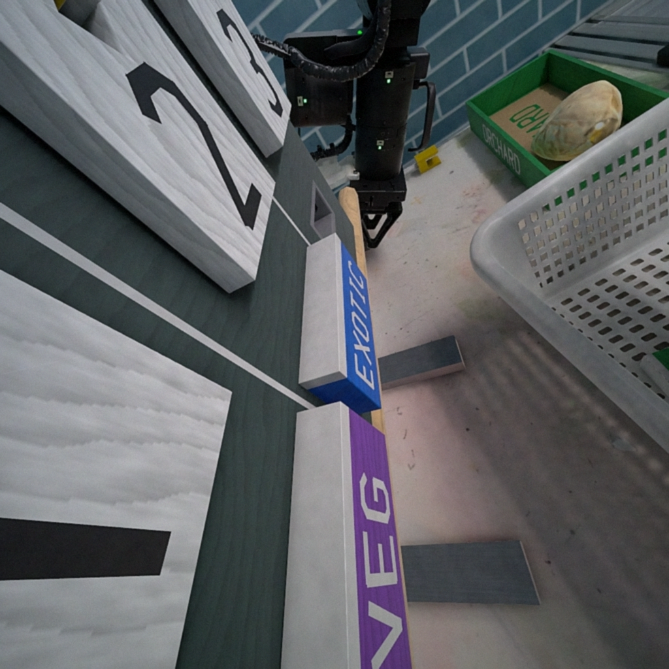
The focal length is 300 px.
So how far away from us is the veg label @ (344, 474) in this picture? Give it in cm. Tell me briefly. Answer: It's 7.8 centimeters away.
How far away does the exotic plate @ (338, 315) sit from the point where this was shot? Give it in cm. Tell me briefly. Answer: I'd estimate 11.0 centimeters.
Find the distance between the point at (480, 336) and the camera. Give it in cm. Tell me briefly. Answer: That's 32.2 centimeters.
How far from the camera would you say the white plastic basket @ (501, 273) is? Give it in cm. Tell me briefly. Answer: Roughly 22.5 centimeters from the viewpoint.
